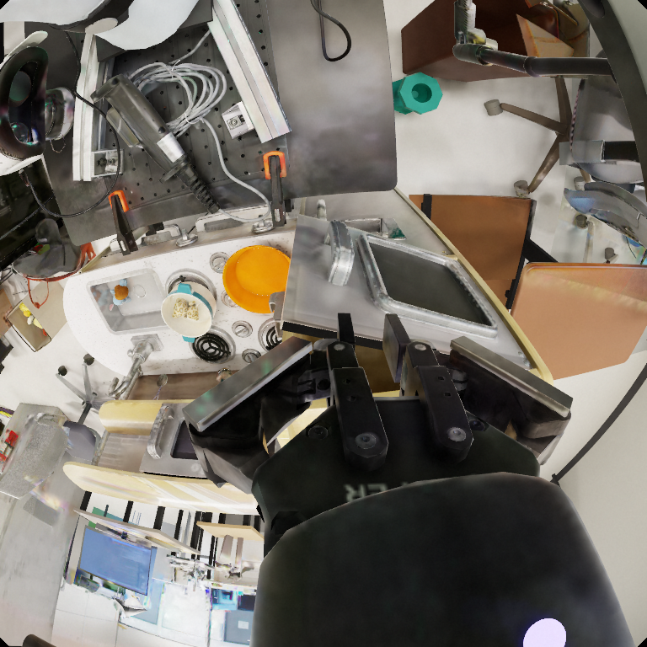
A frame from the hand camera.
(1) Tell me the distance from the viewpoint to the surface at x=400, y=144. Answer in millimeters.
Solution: Estimated at 986 mm.
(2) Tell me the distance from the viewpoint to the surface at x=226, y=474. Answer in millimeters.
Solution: Estimated at 83 mm.
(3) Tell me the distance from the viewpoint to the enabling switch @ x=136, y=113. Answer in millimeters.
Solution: Estimated at 280 mm.
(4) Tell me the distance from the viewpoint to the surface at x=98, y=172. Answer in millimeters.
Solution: Estimated at 342 mm.
